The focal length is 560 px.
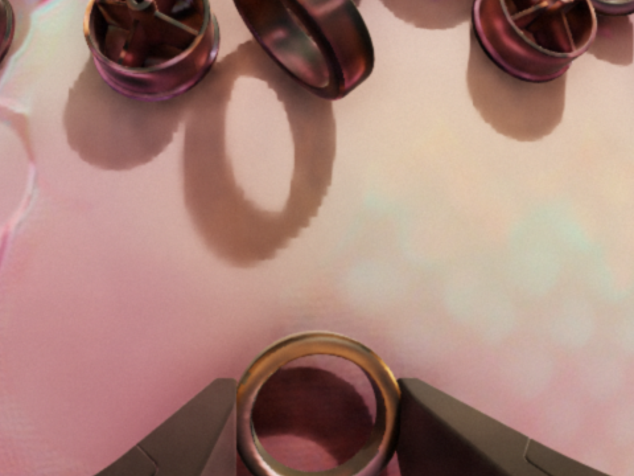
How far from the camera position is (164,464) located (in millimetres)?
64

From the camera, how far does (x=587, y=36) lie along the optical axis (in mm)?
116

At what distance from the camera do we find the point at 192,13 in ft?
0.38

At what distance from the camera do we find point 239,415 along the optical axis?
98mm

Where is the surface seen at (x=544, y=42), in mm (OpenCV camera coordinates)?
(54, -47, 121)

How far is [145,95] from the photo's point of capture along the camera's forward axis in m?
0.11

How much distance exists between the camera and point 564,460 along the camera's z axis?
0.07 m

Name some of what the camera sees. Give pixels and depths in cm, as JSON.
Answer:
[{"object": "loose ring", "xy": [255, 377], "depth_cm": 9.9}]

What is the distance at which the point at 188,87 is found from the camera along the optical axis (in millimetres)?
114

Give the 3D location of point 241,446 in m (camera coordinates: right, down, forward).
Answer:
(-0.014, 0.038, 0.097)

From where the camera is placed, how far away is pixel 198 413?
83 millimetres
